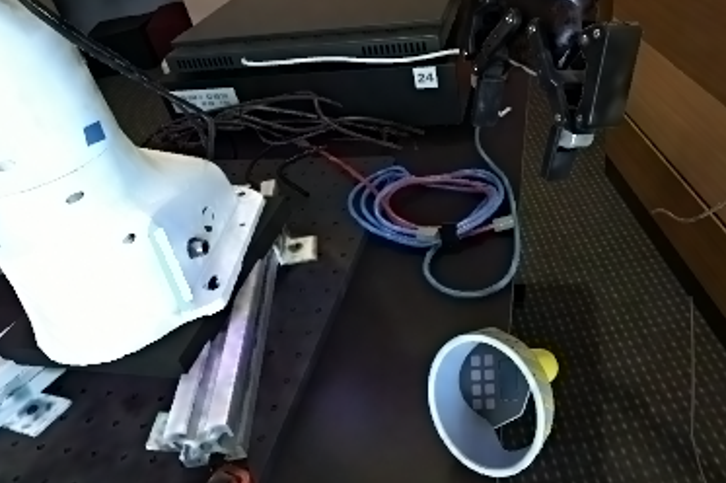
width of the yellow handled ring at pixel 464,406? 8.6 centimetres
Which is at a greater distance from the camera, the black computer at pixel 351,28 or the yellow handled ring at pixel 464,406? the black computer
